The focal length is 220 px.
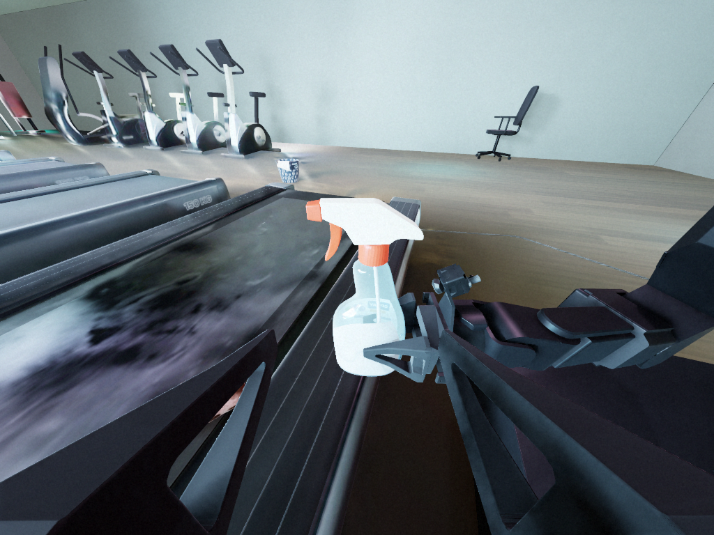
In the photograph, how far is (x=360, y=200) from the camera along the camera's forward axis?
19.5 cm

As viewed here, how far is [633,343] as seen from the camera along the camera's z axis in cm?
30.2

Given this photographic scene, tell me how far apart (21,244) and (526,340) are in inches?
63.23

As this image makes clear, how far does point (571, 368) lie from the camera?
443mm

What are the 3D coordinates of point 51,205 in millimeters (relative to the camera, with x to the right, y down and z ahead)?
(-1580, -323, 1131)

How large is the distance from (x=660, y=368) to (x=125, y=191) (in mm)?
2323

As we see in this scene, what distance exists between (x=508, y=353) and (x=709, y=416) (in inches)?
18.60

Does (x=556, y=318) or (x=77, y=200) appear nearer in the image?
(x=556, y=318)

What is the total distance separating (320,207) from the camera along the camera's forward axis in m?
0.189

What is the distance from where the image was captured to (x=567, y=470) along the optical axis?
0.047 metres

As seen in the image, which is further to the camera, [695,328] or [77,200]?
[77,200]

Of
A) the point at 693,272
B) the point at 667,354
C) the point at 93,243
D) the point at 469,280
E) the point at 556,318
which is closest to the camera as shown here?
the point at 469,280

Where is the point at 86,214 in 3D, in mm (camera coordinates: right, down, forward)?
(-1231, -242, 993)

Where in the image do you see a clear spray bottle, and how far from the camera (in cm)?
(379, 327), 25.3 cm

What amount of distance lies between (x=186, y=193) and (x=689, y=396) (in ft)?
6.754

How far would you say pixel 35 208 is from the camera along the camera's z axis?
108.8 cm

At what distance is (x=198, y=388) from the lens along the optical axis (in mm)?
61

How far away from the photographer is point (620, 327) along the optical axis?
28.9cm
